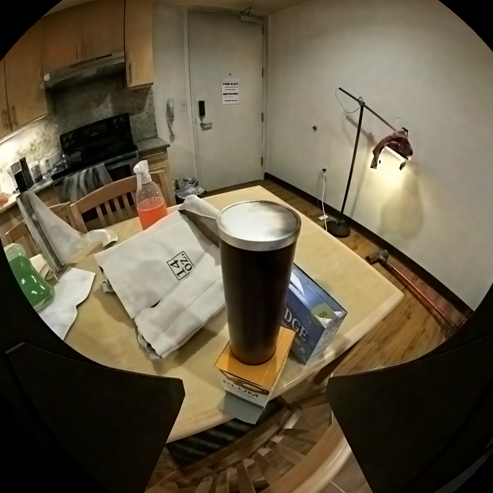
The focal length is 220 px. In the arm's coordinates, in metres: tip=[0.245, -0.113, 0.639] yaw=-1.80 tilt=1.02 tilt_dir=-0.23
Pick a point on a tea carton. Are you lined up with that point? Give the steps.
Tea carton: at (247, 395)
Going straight down, the gripper lands at: (251, 434)
Gap right in the image: about -0.007 m
Gap up in the image: about 0.043 m
Image right, in the arm's axes = (cos(yaw), sin(yaw)) = (cos(-1.80), sin(-1.80)) = (-0.227, -0.974)
Image up, in the arm's axes = (-sin(yaw), cos(yaw)) = (0.974, -0.227)
Move = gap right * image right + gap up * image up = -0.007 * (-0.227, -0.974) + 0.043 * (0.974, -0.227) = (0.043, -0.003) m
Goal = tip + move = (0.245, -0.113) + (0.043, -0.003) = (0.288, -0.116) m
Distance to move = sqrt(0.043^2 + (-0.003)^2) = 0.043 m
Lined up (within 0.02 m)? 0.043 >= 0.02, so no
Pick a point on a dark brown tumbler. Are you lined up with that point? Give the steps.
Dark brown tumbler: at (268, 278)
Going straight down, the gripper lands at: (251, 434)
Gap right in the image: about 0.010 m
Gap up in the image: about 0.068 m
Image right, in the arm's axes = (cos(yaw), sin(yaw)) = (cos(-1.80), sin(-1.80)) = (-0.227, -0.974)
Image up, in the arm's axes = (-sin(yaw), cos(yaw)) = (0.974, -0.227)
Move = gap right * image right + gap up * image up = 0.010 * (-0.227, -0.974) + 0.068 * (0.974, -0.227) = (0.064, -0.025) m
Goal = tip + move = (0.245, -0.113) + (0.064, -0.025) = (0.309, -0.138) m
Distance to move = sqrt(0.064^2 + (-0.025)^2) = 0.069 m
Lined up (within 0.02 m)? 0.069 >= 0.02, so no
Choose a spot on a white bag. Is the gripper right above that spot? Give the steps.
White bag: at (164, 305)
Going straight down, the gripper lands at: (251, 434)
Gap right in the image: about -0.167 m
Gap up in the image: about 0.206 m
Image right, in the arm's axes = (cos(yaw), sin(yaw)) = (cos(-1.80), sin(-1.80)) = (-0.227, -0.974)
Image up, in the arm's axes = (-sin(yaw), cos(yaw)) = (0.974, -0.227)
Move = gap right * image right + gap up * image up = -0.167 * (-0.227, -0.974) + 0.206 * (0.974, -0.227) = (0.239, 0.116) m
Goal = tip + move = (0.245, -0.113) + (0.239, 0.116) = (0.484, 0.003) m
Distance to move = sqrt(0.239^2 + 0.116^2) = 0.266 m
Lined up (within 0.02 m)? 0.266 >= 0.02, so no
